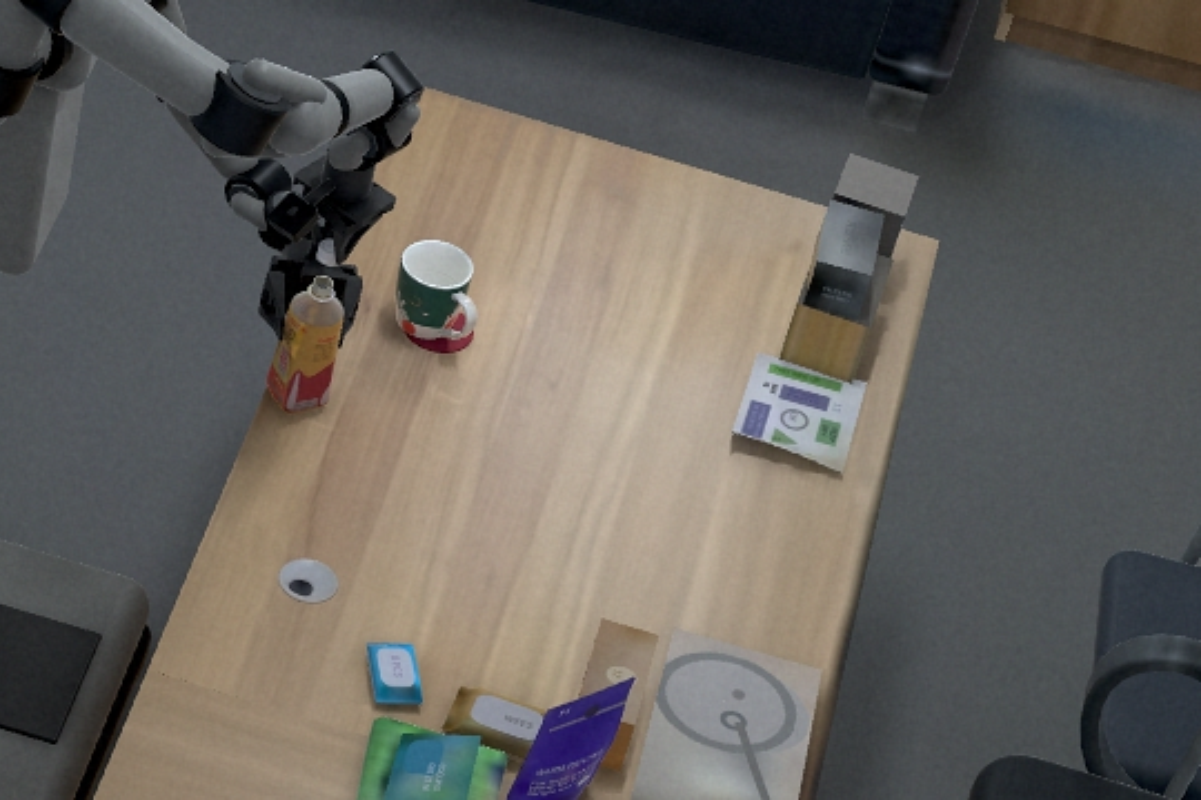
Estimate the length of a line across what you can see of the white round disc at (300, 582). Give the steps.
Real span ≈ 6.7 cm
Edge pixels: (278, 582), (337, 582)
Span in the image = 337 - 278 = 59 px
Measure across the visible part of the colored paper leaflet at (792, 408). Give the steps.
Real span ≈ 13.7 cm
Edge pixels: (745, 393), (853, 428)
Span in the image = √((853 - 745)² + (428 - 393)²) = 114 px
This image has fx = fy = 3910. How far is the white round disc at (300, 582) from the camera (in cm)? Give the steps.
Depth = focal length · real span / span in the image = 3910 · 6.7 / 59 = 444.0 cm
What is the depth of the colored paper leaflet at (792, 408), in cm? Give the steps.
Depth = focal length · real span / span in the image = 3910 · 13.7 / 114 = 469.9 cm
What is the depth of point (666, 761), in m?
4.260
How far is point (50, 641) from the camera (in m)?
4.928
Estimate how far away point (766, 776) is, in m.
4.272
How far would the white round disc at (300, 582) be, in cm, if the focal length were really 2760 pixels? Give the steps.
Depth = focal length · real span / span in the image = 2760 · 6.7 / 59 = 313.4 cm
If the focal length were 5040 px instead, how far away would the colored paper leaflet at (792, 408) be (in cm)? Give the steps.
Depth = focal length · real span / span in the image = 5040 · 13.7 / 114 = 605.7 cm
